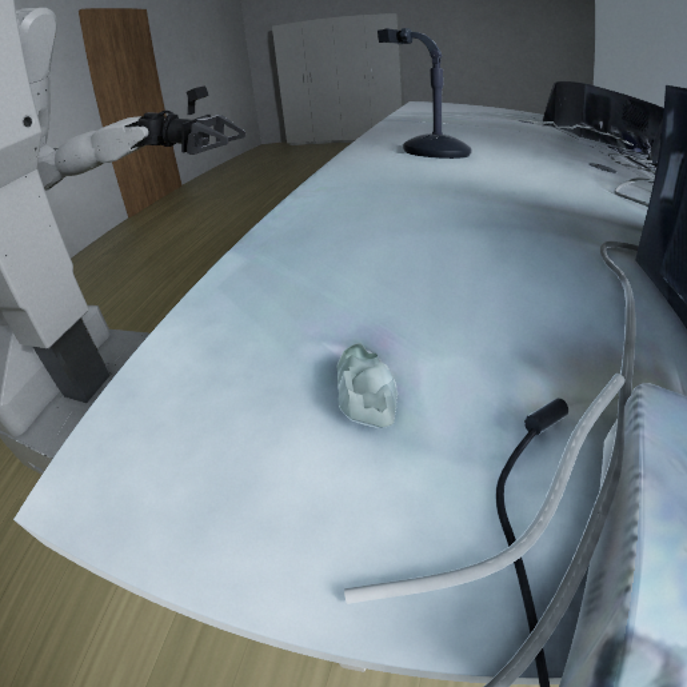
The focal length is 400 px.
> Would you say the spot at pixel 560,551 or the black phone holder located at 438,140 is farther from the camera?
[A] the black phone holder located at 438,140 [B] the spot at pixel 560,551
A
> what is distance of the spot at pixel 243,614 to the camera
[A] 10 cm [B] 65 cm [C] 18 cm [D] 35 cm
A
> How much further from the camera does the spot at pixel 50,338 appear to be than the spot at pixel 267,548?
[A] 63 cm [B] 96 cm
A
